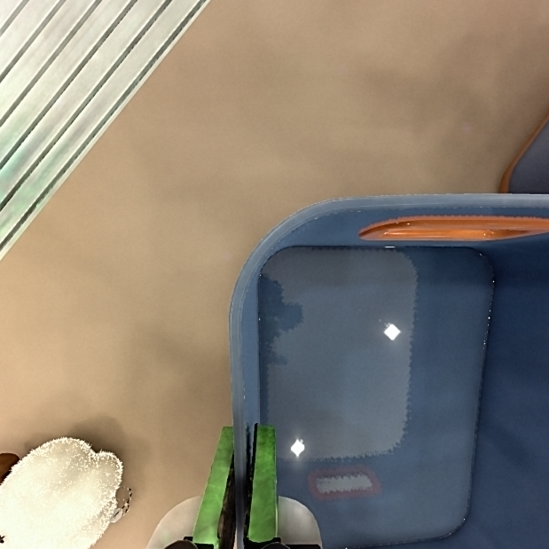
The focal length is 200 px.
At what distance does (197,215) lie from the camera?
0.152 m

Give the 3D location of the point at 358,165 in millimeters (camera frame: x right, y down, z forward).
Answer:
(64, -82, 156)

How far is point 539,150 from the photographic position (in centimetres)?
14.3

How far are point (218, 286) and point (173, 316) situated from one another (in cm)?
4.2

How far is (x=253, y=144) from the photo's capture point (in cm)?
15.0

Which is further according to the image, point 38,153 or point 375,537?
point 38,153

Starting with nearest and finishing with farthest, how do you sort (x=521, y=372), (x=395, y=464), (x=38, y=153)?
(x=521, y=372) → (x=395, y=464) → (x=38, y=153)

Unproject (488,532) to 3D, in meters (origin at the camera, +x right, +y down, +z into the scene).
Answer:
(0.174, 0.211, 0.162)

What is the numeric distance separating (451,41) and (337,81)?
9.1 cm

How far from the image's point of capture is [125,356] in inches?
6.23

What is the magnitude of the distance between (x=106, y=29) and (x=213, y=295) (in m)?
0.384

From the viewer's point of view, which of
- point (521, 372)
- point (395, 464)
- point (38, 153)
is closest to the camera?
point (521, 372)

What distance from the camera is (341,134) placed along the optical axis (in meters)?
0.153

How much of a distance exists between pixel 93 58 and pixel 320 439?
0.501 metres

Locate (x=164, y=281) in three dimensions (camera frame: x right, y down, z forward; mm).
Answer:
(-83, 6, 155)

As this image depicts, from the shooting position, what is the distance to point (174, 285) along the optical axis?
0.511ft

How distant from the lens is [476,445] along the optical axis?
17.0cm

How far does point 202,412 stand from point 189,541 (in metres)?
0.134

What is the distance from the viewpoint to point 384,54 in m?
0.150

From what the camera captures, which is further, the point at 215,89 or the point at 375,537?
the point at 375,537

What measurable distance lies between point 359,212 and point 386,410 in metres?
0.172

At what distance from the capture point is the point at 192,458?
169mm

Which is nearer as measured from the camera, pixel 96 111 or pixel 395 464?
pixel 395 464
